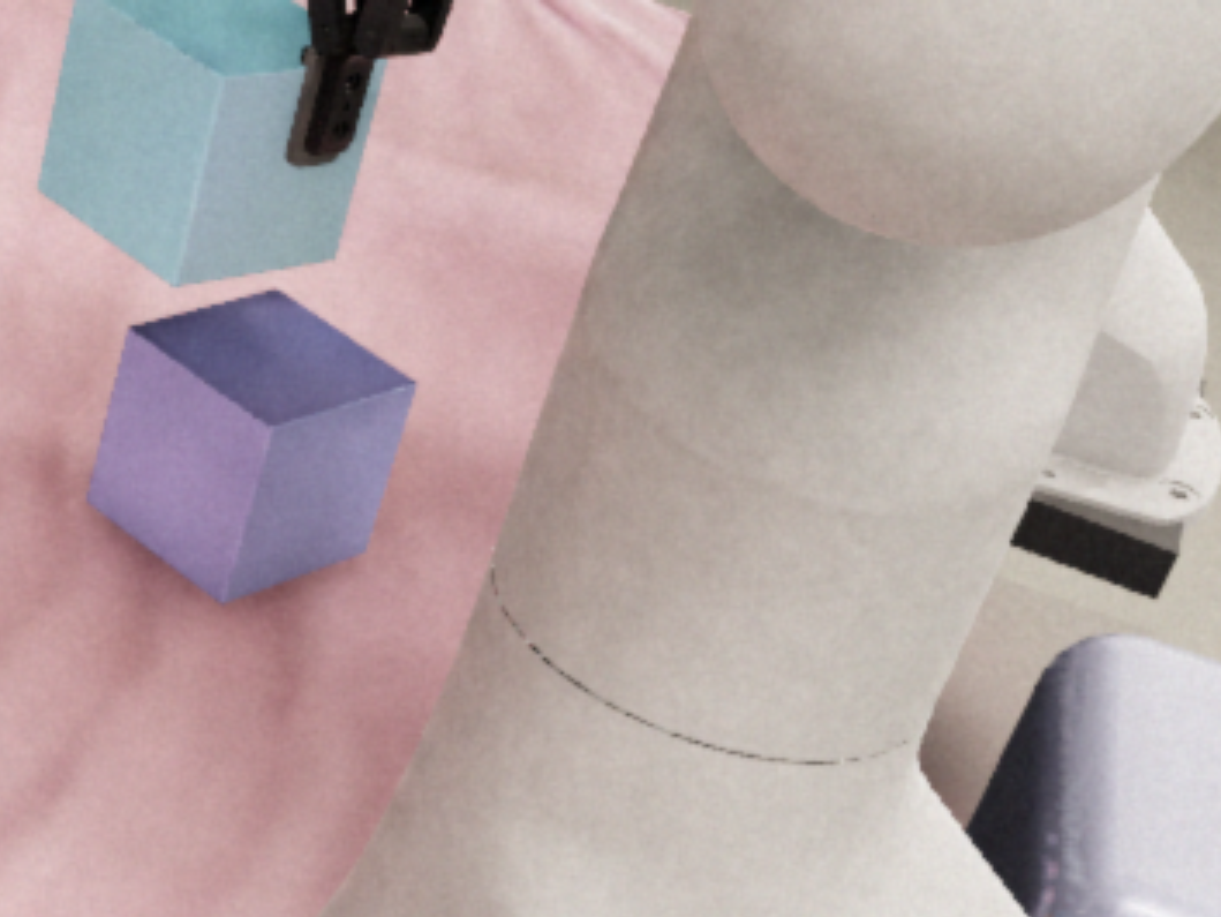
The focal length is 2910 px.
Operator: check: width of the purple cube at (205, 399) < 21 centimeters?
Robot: Yep.
